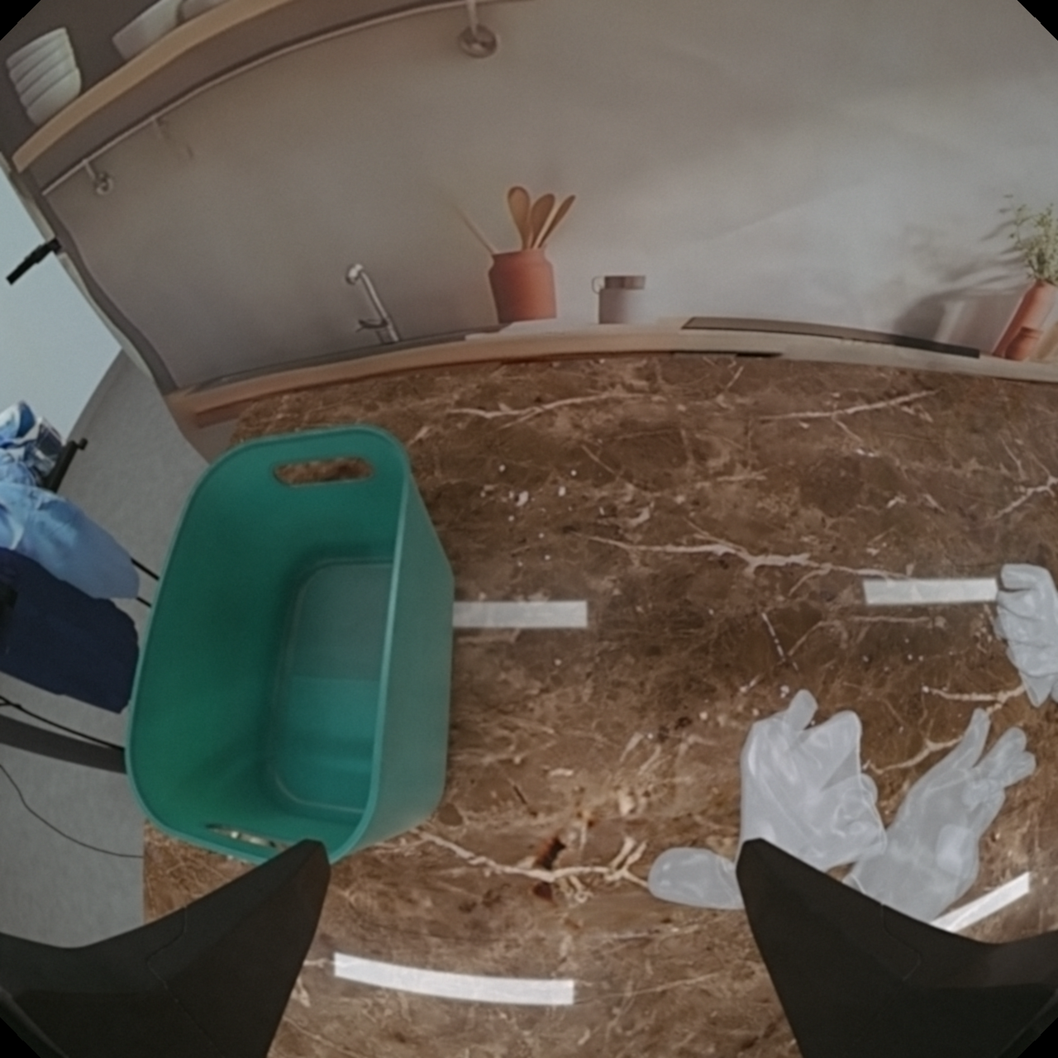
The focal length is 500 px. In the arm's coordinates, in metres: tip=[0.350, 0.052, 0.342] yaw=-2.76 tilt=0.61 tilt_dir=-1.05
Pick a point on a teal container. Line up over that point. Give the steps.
Teal container: pixel (265, 639)
Going straight down, the gripper lands at: (564, 812)
Offset right in the image ≈ -0.233 m
Offset up in the image ≈ 0.117 m
Image right, in the arm's axes = (cos(yaw), sin(yaw)) = (cos(-2.76), sin(-2.76)) = (-0.928, -0.372)
Image up, in the arm's axes = (-sin(yaw), cos(yaw)) = (0.372, -0.928)
Move = offset right * image right + offset up * image up = -0.233 * (-0.928, -0.372) + 0.117 * (0.372, -0.928) = (0.260, -0.022) m
New position = tip + move = (0.350, 0.052) + (0.260, -0.022) = (0.610, 0.030) m
Length of the move = sqrt(0.260^2 + (-0.022)^2) = 0.261 m
Lined up already (within 0.02 m)? 0.261 >= 0.02, so no
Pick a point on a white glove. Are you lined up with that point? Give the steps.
White glove: pixel (942, 801)
Going straight down, the gripper lands at: (564, 812)
Offset right in the image ≈ 0.296 m
Offset up in the image ≈ -0.041 m (measured in the arm's xy plane; from this camera angle, the point appears above the landing spot)
Image right, in the arm's axes = (cos(yaw), sin(yaw)) = (cos(-2.76), sin(-2.76)) = (-0.928, -0.372)
Image up, in the arm's axes = (-sin(yaw), cos(yaw)) = (0.372, -0.928)
Move = offset right * image right + offset up * image up = 0.296 * (-0.928, -0.372) + (-0.041) * (0.372, -0.928) = (-0.290, -0.072) m
New position = tip + move = (0.350, 0.052) + (-0.290, -0.072) = (0.060, -0.020) m
Length of the move = sqrt((-0.290)^2 + (-0.072)^2) = 0.299 m
Lined up (within 0.02 m)? 0.299 >= 0.02, so no
